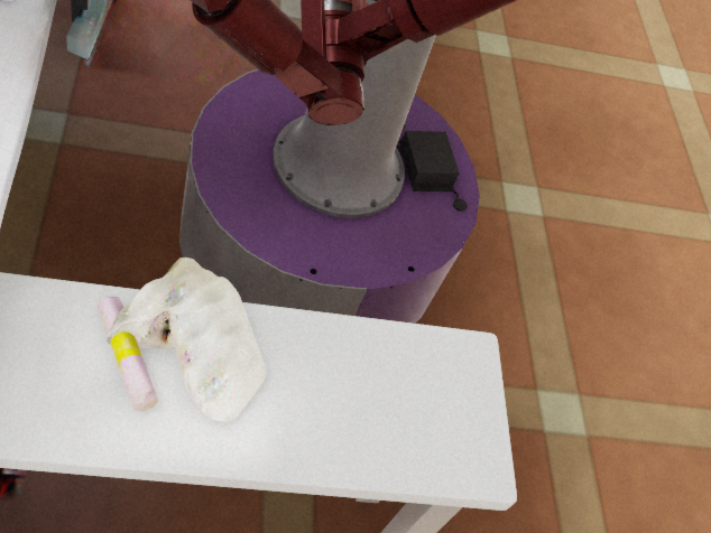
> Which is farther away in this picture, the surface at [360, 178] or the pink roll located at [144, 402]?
the surface at [360, 178]
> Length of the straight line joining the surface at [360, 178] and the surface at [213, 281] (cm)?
approximately 47.6cm
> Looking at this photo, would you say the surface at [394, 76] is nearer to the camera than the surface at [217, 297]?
no
